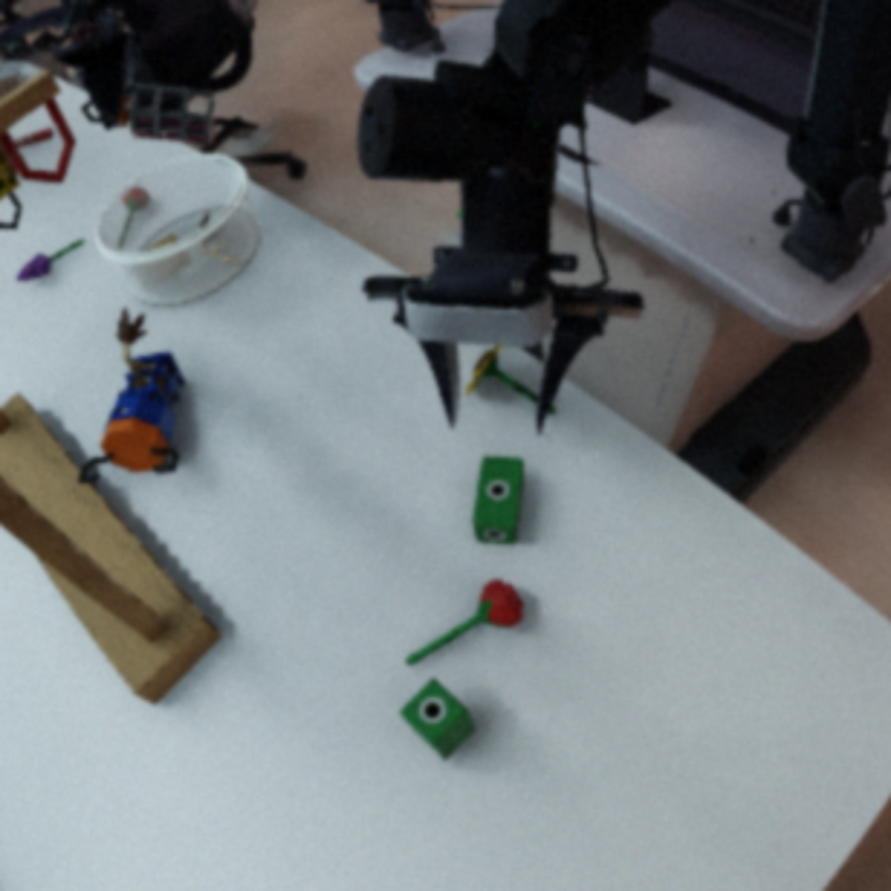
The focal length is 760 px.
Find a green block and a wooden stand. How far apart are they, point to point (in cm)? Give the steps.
Green block: pixel (496, 487), depth ≈ 50.6 cm
Wooden stand: pixel (108, 562), depth ≈ 49.6 cm
Gap across the image ≈ 28.4 cm
Depth gap = 50.6 − 49.6 = 1.0 cm
Straight-line distance = √(gap across the image² + depth gap²) = √(28.4² + 1.0²) = 28.4 cm
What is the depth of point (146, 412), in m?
0.531
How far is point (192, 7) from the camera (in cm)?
126.4
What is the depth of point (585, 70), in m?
0.345
